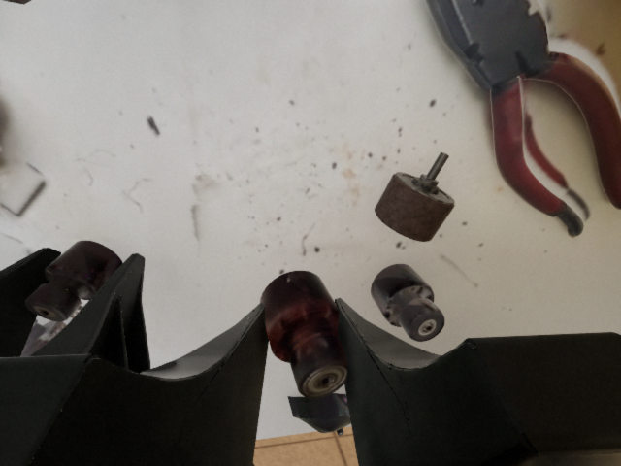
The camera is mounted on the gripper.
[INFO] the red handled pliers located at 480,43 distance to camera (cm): 13
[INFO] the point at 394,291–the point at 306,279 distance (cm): 8
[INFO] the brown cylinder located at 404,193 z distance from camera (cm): 15
